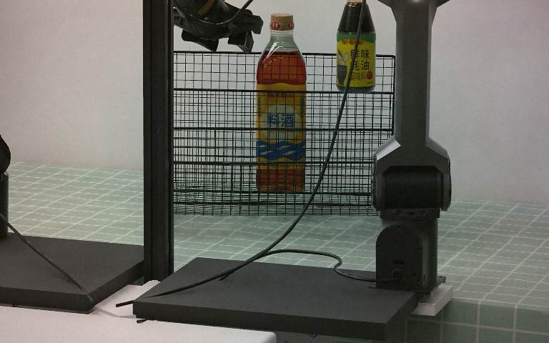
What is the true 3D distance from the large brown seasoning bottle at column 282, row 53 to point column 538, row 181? 0.47 meters.
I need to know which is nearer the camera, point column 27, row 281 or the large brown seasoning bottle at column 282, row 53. Point column 27, row 281.
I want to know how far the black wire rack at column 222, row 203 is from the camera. 3.05 meters.
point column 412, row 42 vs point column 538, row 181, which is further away Point column 538, row 181.
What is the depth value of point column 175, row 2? 2.78 meters.
